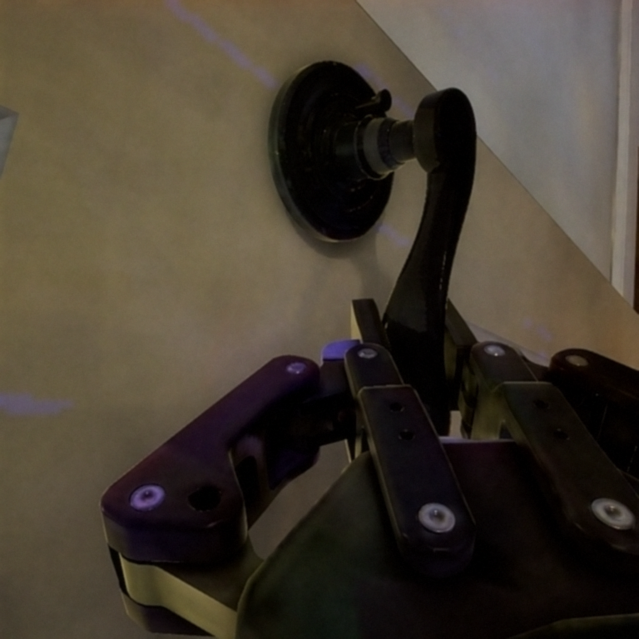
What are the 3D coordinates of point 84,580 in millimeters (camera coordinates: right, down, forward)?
(-64, 71, 132)

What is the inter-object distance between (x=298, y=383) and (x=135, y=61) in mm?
97

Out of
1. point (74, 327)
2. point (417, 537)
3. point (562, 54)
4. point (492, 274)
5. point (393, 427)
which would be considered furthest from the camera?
point (562, 54)

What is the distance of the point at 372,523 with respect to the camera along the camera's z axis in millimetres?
77

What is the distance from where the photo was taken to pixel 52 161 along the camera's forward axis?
0.118 meters

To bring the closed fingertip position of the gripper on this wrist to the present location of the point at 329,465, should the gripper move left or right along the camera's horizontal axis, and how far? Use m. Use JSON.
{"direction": "left", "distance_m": 0.024}

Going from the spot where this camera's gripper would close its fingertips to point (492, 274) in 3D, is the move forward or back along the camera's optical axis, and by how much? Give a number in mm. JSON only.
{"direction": "forward", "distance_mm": 126}

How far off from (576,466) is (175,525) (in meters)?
0.065

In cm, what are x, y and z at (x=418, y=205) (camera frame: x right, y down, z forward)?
(4.8, -5.5, 23.3)

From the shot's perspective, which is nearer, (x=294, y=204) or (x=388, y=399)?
(x=388, y=399)

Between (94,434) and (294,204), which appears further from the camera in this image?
(294,204)

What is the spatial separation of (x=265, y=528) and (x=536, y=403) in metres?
0.120

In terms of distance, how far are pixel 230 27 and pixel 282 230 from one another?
0.065m

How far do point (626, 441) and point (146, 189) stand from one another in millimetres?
140

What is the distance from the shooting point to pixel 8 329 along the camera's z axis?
114mm

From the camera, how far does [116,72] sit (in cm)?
12.7

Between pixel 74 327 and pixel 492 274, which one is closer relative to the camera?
pixel 74 327

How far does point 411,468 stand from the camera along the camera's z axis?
79mm

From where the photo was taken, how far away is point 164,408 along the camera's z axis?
5.72 inches

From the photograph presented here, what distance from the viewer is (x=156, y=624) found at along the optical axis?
84mm

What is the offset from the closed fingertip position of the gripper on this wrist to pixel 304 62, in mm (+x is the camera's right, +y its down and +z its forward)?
(-33, -95, 4)

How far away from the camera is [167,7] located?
0.136 metres

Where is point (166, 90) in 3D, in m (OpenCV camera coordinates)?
(-0.043, -0.065, 0.137)

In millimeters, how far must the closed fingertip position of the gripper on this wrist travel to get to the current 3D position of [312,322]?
35

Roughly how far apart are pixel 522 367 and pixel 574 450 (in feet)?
0.115

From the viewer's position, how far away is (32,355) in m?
0.118

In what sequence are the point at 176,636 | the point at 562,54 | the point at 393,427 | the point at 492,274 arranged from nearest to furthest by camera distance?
the point at 393,427
the point at 176,636
the point at 492,274
the point at 562,54
